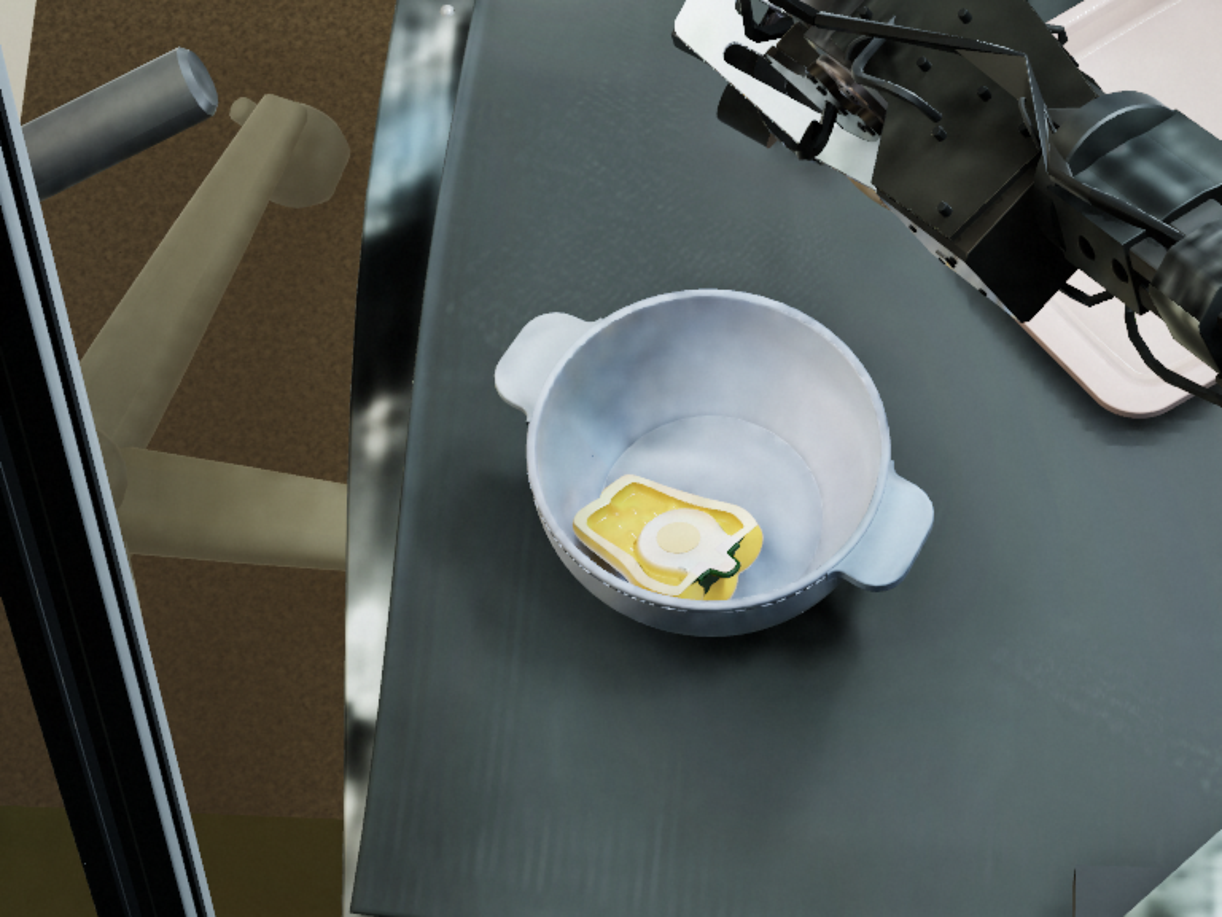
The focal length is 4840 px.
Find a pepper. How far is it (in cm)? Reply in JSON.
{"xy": [649, 542], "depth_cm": 162.3}
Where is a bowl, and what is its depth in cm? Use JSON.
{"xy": [607, 414], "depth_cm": 165.7}
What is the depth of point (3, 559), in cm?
88.7
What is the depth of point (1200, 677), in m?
1.625
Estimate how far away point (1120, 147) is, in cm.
126.9
